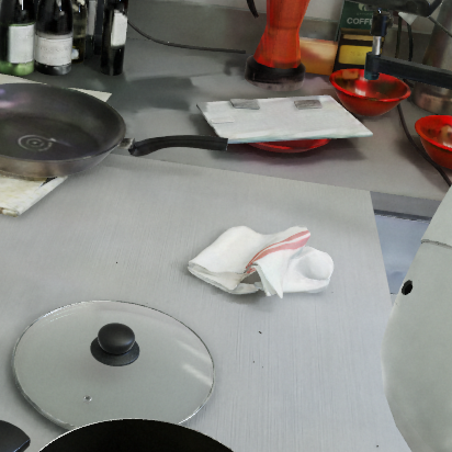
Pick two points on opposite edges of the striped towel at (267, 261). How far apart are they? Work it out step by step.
True span ≈ 20.6 cm
Opposite edges: (187, 263), (332, 260)
Span in pixels = √((332 - 187)² + (263 - 260)²) = 145 px
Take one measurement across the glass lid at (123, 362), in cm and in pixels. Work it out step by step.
True span ≈ 24.6 cm
Opposite edges: (12, 368), (212, 358)
Span in pixels = √((212 - 12)² + (368 - 358)²) = 200 px
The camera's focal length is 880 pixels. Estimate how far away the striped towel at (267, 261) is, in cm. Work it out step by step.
Distance = focal length · true span / span in pixels = 880 · 20.6 / 145 = 125.0 cm
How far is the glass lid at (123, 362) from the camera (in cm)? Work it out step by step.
Distance = focal length · true span / span in pixels = 880 · 24.6 / 200 = 108.2 cm
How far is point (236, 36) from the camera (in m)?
2.077
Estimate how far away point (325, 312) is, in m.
1.214
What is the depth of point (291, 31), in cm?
187.1
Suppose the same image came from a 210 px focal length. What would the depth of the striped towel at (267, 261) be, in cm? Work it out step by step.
Distance = focal length · true span / span in pixels = 210 · 20.6 / 145 = 29.8 cm
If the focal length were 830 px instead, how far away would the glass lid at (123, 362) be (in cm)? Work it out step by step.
Distance = focal length · true span / span in pixels = 830 · 24.6 / 200 = 102.1 cm
